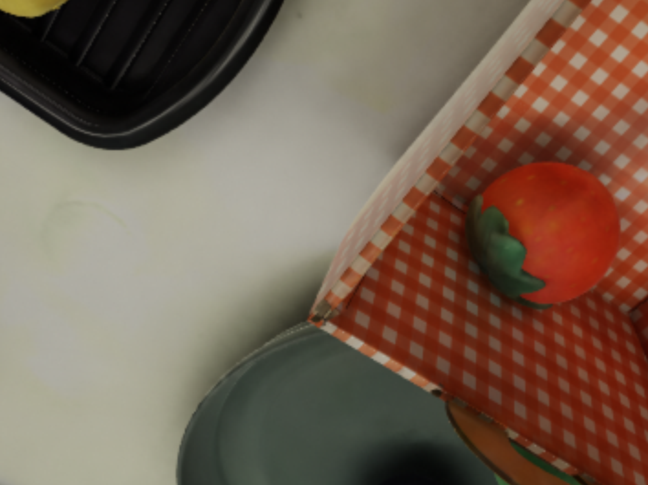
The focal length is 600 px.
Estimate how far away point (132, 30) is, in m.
0.25
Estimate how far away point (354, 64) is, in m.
0.25
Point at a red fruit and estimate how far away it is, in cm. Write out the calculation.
Pixel: (577, 222)
Edge pixels: (478, 267), (613, 199)
Size in the image = √((613 - 478)² + (267 - 199)²) = 151 px
True size ≈ 5.4 cm
Depth = focal length × true size / size in the image = 600 × 5.4 / 151 = 21.5 cm
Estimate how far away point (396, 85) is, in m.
0.25
